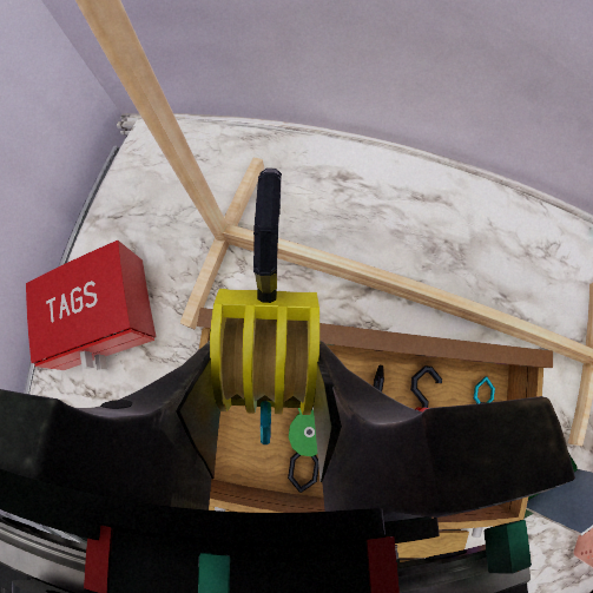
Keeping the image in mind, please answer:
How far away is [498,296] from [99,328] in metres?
0.535

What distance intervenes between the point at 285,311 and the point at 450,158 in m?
0.532

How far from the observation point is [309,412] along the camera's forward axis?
0.438ft

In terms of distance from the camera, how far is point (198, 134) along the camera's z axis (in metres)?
0.533

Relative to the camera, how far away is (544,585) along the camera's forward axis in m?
0.306

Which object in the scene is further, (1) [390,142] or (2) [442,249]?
(1) [390,142]

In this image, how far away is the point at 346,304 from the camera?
0.443 metres

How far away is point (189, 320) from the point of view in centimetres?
42.4

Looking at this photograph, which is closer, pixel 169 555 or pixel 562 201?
pixel 169 555

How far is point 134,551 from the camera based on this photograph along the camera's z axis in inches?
0.97

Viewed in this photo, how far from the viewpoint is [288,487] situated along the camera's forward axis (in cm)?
33.8

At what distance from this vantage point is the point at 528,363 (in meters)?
0.283

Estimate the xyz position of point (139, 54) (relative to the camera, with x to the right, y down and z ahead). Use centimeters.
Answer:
(-10.2, -15.9, 17.0)

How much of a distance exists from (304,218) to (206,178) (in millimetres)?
171

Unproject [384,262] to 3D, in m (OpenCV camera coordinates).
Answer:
(0.120, -0.047, 0.457)

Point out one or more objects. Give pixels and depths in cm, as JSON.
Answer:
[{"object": "wooden rack", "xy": [146, 94], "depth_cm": 20.0}, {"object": "red box", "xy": [98, 321], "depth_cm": 37.2}, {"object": "triple pulley block", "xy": [251, 371], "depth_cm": 11.7}]

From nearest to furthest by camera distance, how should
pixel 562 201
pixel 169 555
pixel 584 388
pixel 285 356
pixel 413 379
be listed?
pixel 169 555 → pixel 285 356 → pixel 413 379 → pixel 584 388 → pixel 562 201

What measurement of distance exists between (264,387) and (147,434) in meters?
0.069
